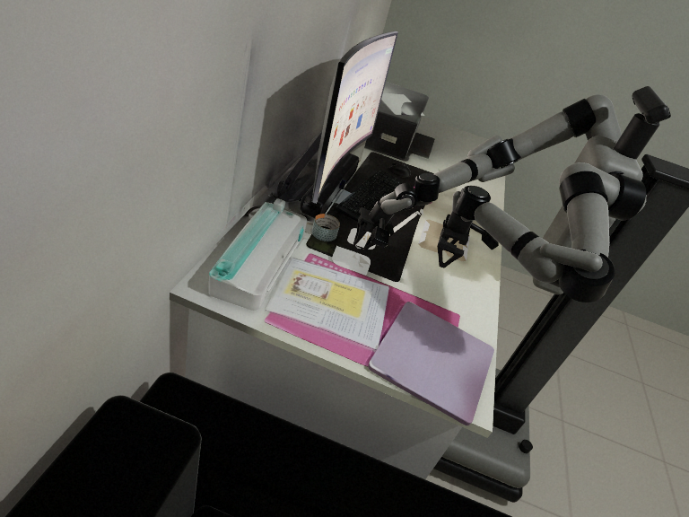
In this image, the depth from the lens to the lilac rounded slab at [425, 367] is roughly 1.1 m.
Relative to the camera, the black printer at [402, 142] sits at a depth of 1.9 m.
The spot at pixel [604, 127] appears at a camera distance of 1.3 m.
